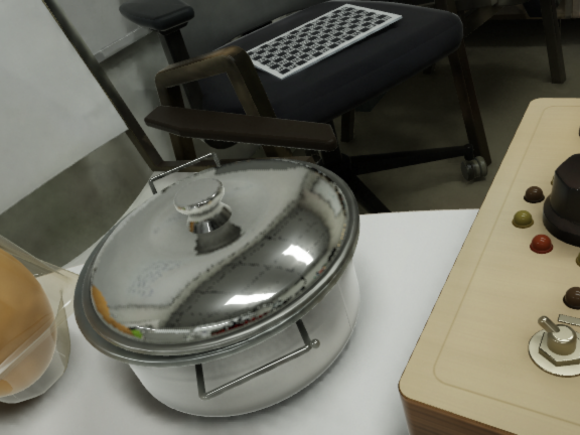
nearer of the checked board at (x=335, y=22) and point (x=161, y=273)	Point (x=161, y=273)
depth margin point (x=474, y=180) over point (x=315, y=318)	1280 millimetres
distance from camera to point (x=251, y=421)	165 millimetres
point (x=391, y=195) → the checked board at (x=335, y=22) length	522 millimetres
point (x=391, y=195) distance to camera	1481 millimetres
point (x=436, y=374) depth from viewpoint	128 millimetres
